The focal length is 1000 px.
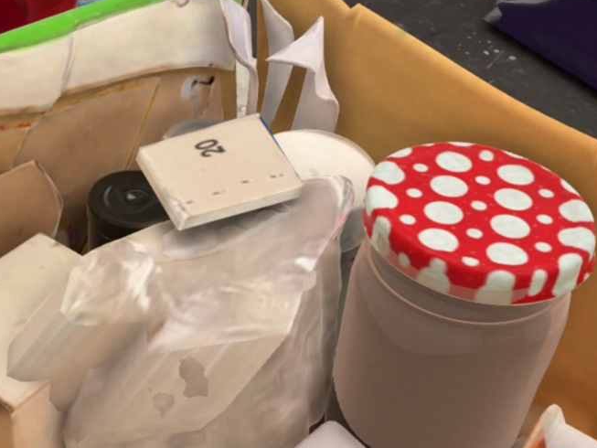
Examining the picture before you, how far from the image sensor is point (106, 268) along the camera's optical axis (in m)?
0.255

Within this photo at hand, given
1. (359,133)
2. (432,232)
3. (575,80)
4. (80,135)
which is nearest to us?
(432,232)

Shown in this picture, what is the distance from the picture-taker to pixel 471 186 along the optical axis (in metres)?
0.269

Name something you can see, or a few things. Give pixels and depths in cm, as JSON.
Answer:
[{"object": "crumpled translucent bag", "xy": [162, 385], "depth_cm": 25.8}]

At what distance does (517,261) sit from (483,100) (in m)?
0.073

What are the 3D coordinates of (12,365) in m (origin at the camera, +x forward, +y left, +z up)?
(0.256, 0.074, -0.037)

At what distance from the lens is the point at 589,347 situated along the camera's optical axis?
31.4cm

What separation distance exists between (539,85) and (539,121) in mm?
183

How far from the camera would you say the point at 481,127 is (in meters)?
0.305

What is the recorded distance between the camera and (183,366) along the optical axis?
256 millimetres

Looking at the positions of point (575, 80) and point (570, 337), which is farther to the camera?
point (575, 80)

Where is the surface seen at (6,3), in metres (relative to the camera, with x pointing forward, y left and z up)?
(0.423, 0.125, 0.094)

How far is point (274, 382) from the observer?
0.893 ft

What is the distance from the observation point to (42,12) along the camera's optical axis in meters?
0.428

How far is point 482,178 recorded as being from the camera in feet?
0.894

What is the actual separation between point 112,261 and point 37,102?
6.6 cm

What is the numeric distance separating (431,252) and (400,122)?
0.094 meters

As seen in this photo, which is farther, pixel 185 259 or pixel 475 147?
pixel 475 147
